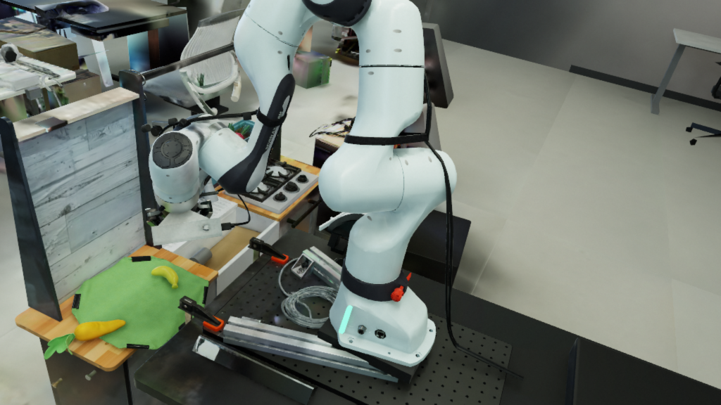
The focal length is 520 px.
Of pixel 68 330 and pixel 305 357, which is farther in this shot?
pixel 68 330

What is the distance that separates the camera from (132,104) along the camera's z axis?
1290 mm

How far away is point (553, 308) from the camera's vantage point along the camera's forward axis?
2.426 m

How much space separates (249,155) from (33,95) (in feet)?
5.930

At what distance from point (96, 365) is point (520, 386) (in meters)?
0.921

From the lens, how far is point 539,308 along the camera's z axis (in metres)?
2.412

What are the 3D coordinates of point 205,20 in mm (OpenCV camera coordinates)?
(-753, -886, 2535)

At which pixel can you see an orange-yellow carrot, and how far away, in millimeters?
(106, 328), 1207 millimeters

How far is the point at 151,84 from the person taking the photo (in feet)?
9.429

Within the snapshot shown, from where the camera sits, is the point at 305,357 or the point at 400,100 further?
the point at 305,357

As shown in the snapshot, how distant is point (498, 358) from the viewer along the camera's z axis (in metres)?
1.129

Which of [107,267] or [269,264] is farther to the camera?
[107,267]

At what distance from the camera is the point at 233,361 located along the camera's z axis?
1020 mm

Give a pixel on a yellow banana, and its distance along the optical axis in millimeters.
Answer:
(165, 273), 1384 millimeters

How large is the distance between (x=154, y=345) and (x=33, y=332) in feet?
0.900

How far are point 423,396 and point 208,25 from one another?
2.175 metres

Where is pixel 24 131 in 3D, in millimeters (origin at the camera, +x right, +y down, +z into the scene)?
(-666, -142, 1032)

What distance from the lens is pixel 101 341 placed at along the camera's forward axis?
120.1 cm

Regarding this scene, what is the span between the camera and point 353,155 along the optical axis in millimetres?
850
